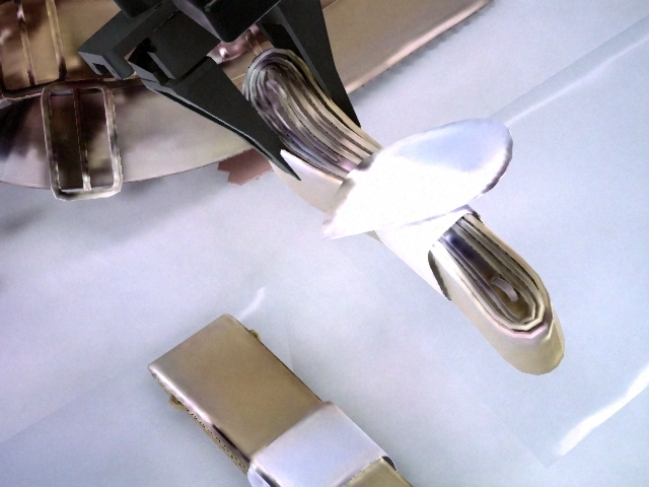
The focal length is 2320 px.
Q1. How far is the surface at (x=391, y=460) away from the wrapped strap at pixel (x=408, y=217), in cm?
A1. 13.7

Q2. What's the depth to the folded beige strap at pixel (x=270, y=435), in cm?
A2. 103.8

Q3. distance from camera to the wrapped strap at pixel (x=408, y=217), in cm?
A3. 94.0

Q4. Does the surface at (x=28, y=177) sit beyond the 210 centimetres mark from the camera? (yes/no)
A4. No.

